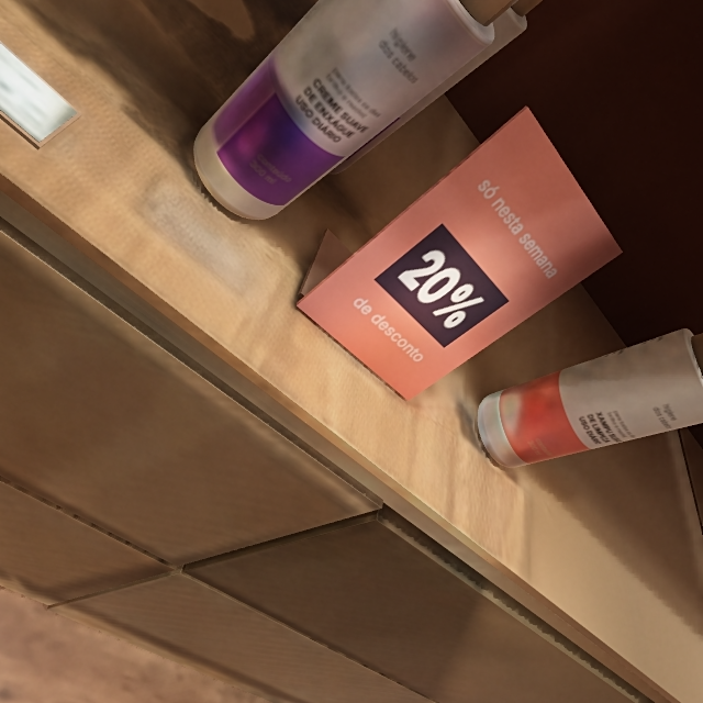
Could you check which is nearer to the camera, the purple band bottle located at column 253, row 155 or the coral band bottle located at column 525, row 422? Looking at the purple band bottle located at column 253, row 155 and the coral band bottle located at column 525, row 422, what sits nearer the lens is the purple band bottle.
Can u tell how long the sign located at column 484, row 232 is At its longest, the sign located at column 484, row 232 measures roughly 5.9 in.
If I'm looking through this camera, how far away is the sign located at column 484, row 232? The camera sees the sign located at column 484, row 232 at a depth of 10.9 in.
